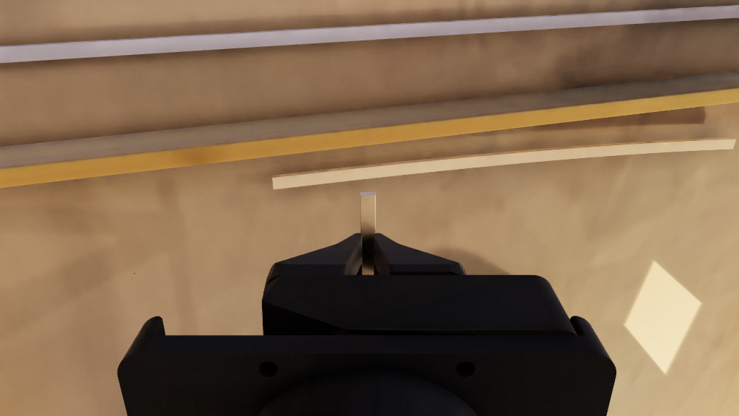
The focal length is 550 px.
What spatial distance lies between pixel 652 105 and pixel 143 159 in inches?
8.94

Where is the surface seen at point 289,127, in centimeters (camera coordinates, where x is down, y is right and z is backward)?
(-3.4, -3.4, -23.3)

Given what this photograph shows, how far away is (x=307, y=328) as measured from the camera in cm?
12.6

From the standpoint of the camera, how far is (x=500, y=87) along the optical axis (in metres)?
0.269

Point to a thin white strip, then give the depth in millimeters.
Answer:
[602, 19], 264 millimeters

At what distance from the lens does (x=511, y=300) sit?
0.412 feet

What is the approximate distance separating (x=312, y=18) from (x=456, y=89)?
7.7cm

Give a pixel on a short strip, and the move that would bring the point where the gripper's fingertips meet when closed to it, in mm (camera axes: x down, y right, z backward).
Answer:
(285, 181), offset (-28, -37, -31)

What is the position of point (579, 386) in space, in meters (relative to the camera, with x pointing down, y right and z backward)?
(0.037, 0.043, -0.113)

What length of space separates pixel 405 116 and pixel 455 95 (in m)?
0.038

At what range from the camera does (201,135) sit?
0.227 metres

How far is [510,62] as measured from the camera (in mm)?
265

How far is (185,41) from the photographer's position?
22.1cm

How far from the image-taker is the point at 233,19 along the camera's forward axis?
22.7 cm

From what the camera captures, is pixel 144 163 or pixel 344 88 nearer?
pixel 144 163

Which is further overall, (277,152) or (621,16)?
(621,16)

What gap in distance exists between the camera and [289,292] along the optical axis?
129 mm

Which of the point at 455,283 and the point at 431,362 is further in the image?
the point at 455,283

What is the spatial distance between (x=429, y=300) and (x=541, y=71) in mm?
183
